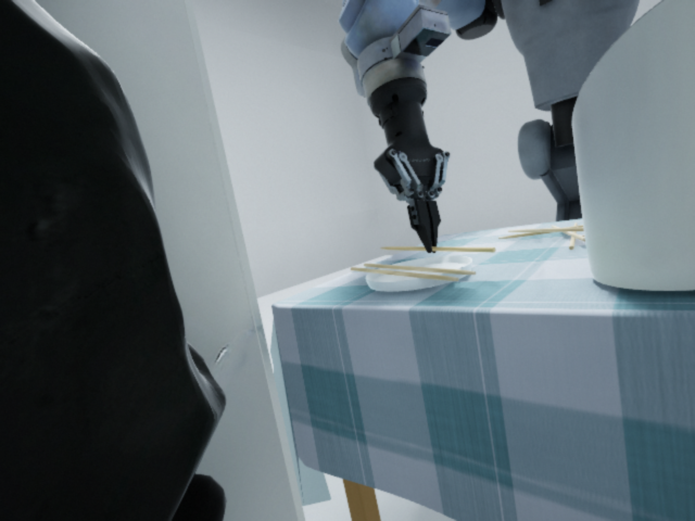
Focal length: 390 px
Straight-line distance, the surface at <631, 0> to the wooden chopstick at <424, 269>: 76.5 centimetres.
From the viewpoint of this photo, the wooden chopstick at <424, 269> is 41.3 centimetres away.
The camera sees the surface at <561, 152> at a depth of 91.0 centimetres.
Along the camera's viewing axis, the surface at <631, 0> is 74.3 centimetres out.
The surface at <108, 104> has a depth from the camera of 26.0 centimetres.
